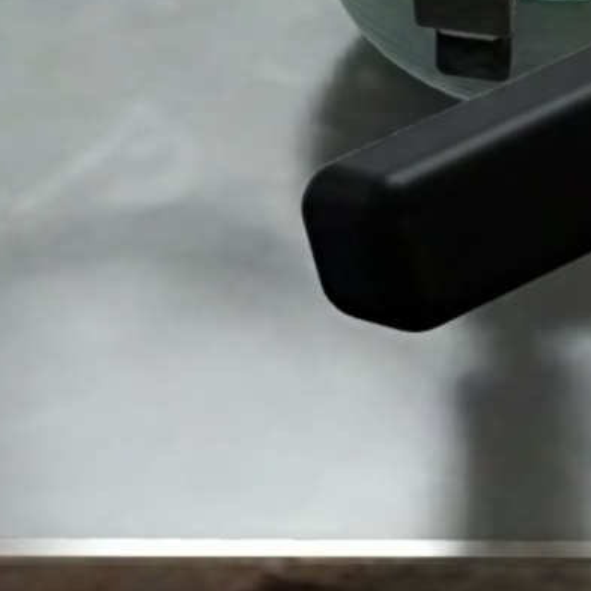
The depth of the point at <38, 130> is 113 cm.
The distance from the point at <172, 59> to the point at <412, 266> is 54 cm.
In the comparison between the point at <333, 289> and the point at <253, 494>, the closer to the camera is the point at <333, 289>.
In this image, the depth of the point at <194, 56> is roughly 116 cm.
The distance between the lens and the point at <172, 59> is 116 cm.
